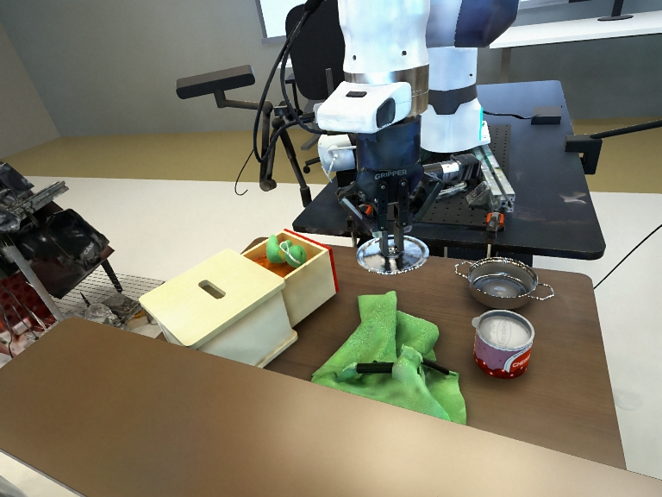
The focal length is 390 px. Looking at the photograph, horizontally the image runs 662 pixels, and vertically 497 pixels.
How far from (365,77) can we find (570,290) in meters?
0.453

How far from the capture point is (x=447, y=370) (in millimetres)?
485

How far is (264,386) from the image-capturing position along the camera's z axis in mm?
360

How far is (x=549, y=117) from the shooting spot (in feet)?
3.742

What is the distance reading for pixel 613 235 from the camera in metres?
1.839

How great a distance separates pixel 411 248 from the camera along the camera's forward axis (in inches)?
20.87

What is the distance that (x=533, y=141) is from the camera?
1.062 metres

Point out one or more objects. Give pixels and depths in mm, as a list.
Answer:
- purple container (501, 357): 457 mm
- green yellow plush toy (274, 254): 591 mm
- steel pot lid (414, 252): 522 mm

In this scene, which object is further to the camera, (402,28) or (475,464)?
(402,28)

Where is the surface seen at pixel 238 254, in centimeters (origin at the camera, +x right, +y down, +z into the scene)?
(-14.2, 1.0, 59.3)

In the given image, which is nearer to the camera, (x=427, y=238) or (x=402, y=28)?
(x=402, y=28)

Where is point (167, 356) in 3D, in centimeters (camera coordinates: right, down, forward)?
(-17.3, 11.5, 40.9)

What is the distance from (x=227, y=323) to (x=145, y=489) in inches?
7.84

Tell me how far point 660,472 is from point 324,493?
3.864 feet

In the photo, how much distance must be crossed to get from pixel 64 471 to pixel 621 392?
4.696 ft

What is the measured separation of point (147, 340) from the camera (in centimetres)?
43.5

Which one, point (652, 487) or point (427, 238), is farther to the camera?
point (427, 238)

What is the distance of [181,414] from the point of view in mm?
348
